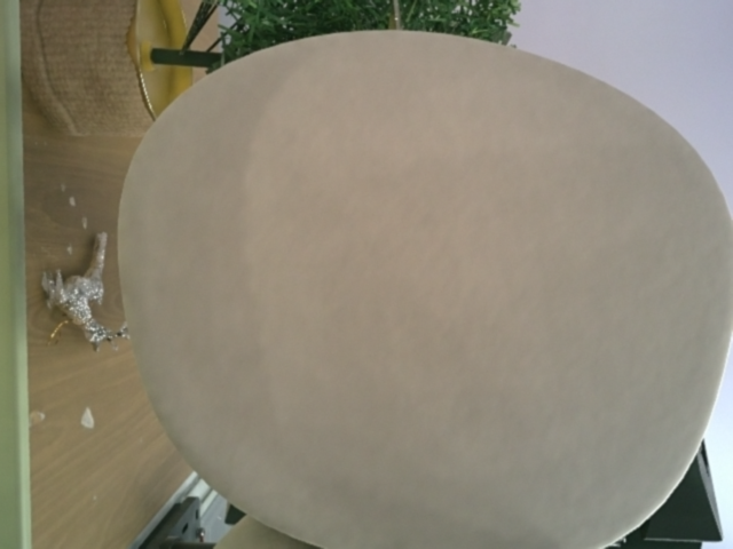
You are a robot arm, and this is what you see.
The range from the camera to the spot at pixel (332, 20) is 350 millimetres.
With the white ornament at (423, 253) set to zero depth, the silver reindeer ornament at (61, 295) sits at 317 millimetres.
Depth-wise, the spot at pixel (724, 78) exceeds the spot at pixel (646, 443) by 733 millimetres.
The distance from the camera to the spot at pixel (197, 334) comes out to 73 millimetres.
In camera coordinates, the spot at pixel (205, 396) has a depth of 72 millimetres.
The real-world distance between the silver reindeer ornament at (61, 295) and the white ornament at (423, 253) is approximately 370 millimetres.
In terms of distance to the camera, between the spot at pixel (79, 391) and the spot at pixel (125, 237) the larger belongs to the spot at pixel (79, 391).
